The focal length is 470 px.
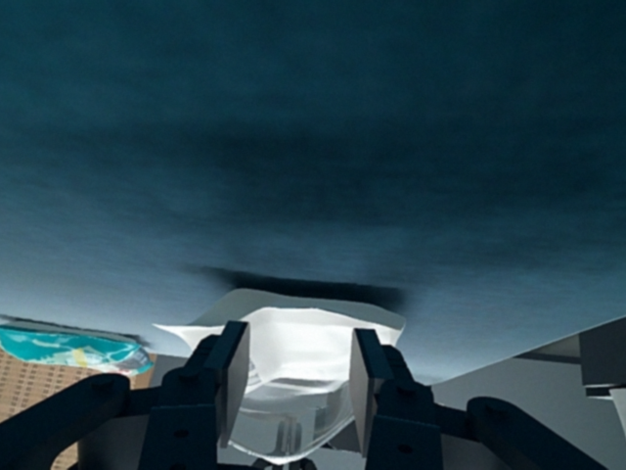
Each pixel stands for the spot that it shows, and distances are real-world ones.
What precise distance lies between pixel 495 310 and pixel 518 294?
3.0 centimetres

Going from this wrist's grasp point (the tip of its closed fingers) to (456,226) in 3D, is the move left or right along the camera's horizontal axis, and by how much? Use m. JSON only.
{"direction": "right", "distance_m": 0.037}

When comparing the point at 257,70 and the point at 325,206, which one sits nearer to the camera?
the point at 257,70

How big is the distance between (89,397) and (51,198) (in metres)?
0.055

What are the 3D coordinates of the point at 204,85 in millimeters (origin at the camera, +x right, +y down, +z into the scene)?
(-16, -22, 68)

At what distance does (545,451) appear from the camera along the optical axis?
90 mm

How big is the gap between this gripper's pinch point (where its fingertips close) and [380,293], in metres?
0.049

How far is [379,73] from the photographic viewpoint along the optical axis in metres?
0.062

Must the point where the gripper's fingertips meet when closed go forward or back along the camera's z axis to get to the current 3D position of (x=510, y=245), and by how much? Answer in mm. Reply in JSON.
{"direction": "back", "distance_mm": 32}

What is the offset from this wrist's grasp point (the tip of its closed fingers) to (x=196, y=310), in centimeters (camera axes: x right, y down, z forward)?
(-6.8, 0.7, 13.8)

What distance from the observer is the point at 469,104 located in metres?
0.066

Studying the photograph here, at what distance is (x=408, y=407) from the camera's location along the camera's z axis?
102 mm

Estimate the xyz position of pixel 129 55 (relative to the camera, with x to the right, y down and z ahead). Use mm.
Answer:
(-25, -25, 63)

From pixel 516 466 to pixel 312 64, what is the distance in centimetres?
8.2

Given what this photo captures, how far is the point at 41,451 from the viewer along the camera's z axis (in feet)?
0.268

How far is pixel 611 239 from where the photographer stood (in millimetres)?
107

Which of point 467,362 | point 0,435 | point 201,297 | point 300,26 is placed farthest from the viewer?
point 467,362

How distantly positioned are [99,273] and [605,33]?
0.208m

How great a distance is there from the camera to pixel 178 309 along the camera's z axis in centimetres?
29.1

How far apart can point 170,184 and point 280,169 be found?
29 millimetres

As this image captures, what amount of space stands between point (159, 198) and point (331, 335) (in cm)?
9.7

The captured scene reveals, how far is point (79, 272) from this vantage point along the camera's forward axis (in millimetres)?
213

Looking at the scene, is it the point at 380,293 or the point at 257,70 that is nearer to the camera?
the point at 257,70

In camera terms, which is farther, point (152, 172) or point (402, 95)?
point (152, 172)

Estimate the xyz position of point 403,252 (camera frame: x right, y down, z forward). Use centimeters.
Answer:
(2.5, 0.5, 13.1)

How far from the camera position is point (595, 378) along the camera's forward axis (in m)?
0.456

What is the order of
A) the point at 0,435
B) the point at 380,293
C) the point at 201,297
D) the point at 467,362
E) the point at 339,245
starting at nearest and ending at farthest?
the point at 0,435, the point at 339,245, the point at 380,293, the point at 201,297, the point at 467,362
